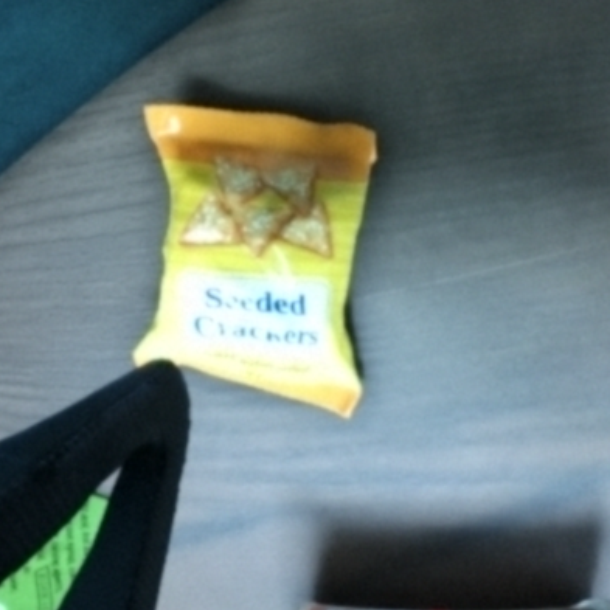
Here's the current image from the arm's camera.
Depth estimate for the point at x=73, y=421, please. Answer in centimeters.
Around 7.4cm.

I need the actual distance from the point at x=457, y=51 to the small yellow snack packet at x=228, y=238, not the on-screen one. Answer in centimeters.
Around 8.4cm.

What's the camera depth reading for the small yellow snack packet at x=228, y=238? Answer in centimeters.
Around 14.7cm.

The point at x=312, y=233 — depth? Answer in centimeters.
Around 14.5cm.

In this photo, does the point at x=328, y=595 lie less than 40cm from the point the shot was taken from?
Yes.

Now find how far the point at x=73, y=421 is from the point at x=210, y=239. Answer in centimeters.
Around 8.0cm.

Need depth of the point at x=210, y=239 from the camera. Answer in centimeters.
Around 14.7cm.

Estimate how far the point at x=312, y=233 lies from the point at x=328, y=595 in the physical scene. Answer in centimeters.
Around 13.4cm.

